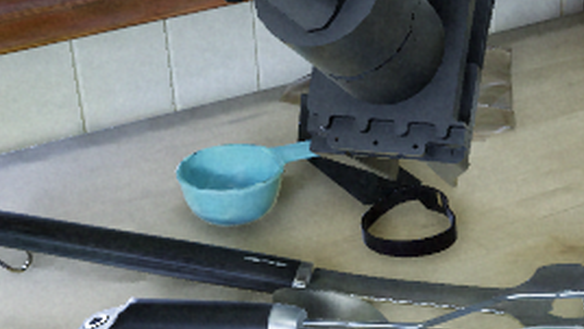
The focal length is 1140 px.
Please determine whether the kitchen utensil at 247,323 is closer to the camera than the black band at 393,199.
Yes.
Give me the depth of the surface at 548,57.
98.7 cm.
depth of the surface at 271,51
102.2 cm.
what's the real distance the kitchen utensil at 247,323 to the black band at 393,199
18.2 cm.
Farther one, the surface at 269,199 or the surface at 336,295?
The surface at 269,199.
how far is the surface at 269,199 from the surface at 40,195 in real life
18.0 cm.
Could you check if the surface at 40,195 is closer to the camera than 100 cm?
Yes.
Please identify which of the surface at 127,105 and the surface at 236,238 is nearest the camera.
The surface at 236,238.
